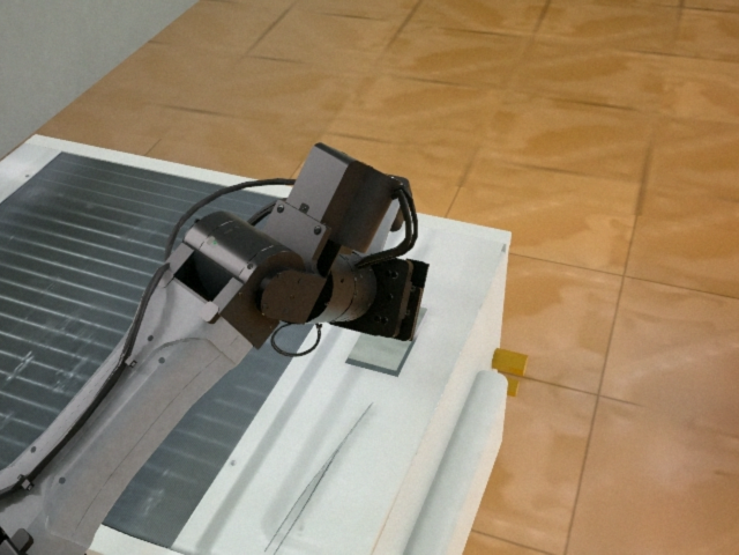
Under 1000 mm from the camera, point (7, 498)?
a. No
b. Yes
b
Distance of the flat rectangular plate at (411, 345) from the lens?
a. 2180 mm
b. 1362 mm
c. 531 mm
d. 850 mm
d
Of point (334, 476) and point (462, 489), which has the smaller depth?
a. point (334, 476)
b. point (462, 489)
a
